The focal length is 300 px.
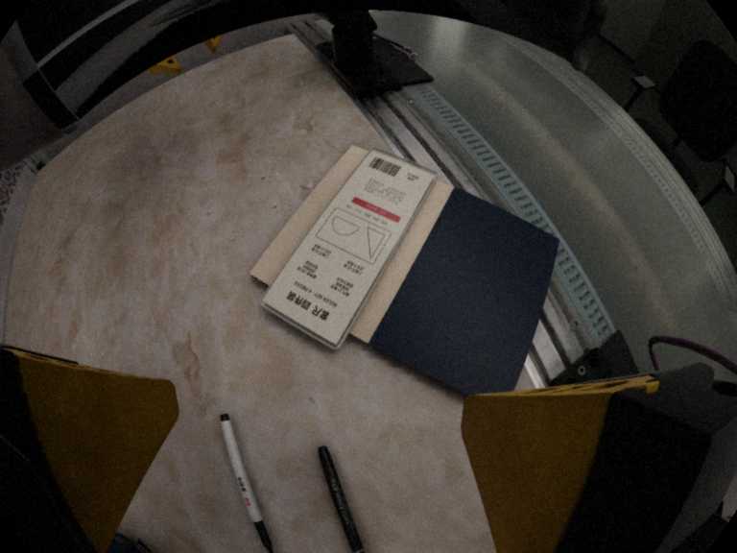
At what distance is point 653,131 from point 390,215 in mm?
1717

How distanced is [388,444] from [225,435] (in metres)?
0.13

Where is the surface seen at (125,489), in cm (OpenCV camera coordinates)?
(-6.7, 5.9, 4.8)

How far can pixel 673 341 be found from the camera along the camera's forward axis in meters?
0.14

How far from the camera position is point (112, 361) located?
9.07 inches

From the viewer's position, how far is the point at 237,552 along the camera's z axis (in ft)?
0.55

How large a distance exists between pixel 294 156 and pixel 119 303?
0.875ft

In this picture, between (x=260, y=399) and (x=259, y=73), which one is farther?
(x=259, y=73)

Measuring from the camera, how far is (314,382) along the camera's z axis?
0.23 metres

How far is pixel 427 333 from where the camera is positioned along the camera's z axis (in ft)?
0.77

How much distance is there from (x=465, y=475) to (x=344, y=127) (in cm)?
39.7

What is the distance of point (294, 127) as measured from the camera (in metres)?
0.35

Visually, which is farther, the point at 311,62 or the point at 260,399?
the point at 311,62

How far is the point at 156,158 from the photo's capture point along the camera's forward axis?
0.34 m

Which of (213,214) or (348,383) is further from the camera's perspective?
(213,214)

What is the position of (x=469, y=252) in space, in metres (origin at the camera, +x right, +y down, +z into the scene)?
(0.092, -0.021, 0.263)

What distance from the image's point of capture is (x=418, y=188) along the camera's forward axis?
0.28 meters
